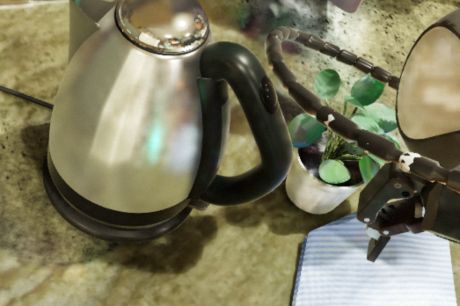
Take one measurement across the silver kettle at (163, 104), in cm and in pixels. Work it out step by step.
Physical size ≈ 20.5 cm
Opposite edges: (51, 113), (277, 95)
Size in the image = √((277 − 51)² + (113 − 95)²) = 227 px
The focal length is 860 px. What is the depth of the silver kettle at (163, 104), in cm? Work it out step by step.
Distance = focal length × physical size ÷ size in the image = 860 × 20.5 ÷ 227 = 77.7 cm
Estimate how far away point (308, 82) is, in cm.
102.8
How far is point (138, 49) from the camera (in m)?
0.70
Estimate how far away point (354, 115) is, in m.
0.82
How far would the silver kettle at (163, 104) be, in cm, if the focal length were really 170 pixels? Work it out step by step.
Distance = focal length × physical size ÷ size in the image = 170 × 20.5 ÷ 227 = 15.4 cm
